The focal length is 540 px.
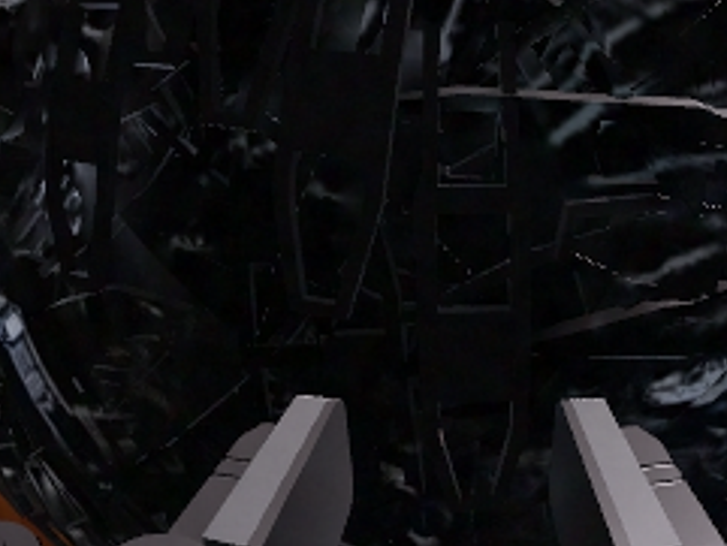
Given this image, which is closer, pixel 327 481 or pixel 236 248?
pixel 327 481

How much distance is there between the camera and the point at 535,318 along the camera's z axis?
0.11m

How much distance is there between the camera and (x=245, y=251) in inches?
4.60

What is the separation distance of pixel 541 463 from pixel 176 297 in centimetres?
9.9

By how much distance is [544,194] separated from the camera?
0.11 meters

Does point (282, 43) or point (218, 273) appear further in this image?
point (218, 273)

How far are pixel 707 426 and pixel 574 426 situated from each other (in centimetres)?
7.8

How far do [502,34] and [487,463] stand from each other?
95 millimetres

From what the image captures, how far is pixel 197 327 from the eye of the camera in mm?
128

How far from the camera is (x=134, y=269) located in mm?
141

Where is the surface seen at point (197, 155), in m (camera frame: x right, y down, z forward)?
(-0.039, -0.026, 0.120)

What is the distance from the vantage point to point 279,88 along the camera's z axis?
11.4cm

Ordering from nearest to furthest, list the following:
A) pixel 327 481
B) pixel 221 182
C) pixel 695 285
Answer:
pixel 327 481 → pixel 695 285 → pixel 221 182

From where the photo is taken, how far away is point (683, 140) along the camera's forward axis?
0.304 ft

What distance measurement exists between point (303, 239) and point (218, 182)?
2.5cm

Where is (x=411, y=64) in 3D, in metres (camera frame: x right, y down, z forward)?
(0.009, -0.043, 0.106)

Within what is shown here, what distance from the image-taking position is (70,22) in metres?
0.12
